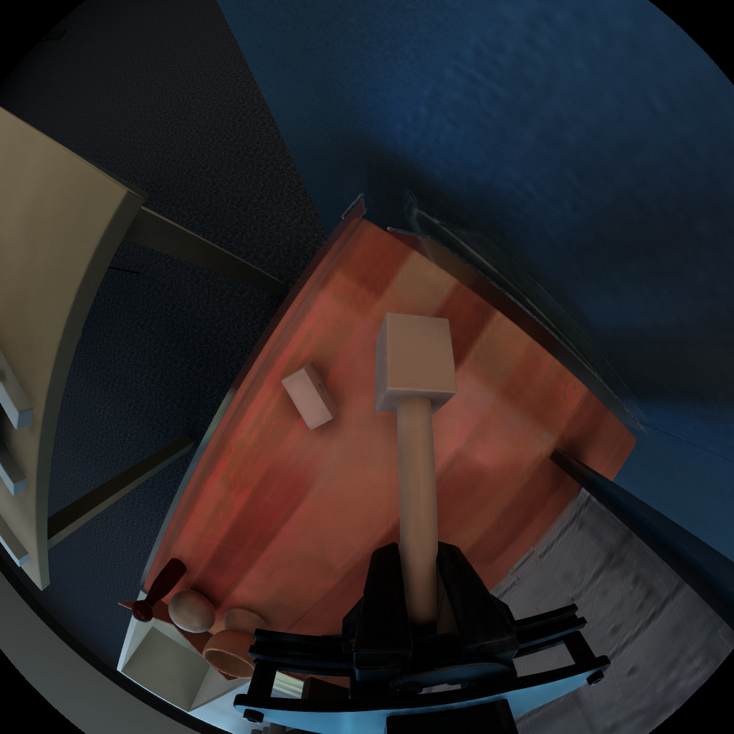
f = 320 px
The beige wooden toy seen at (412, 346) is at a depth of 11.7 cm.
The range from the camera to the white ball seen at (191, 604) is 17.6 cm.
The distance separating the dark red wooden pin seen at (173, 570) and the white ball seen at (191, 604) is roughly 3.1 cm.
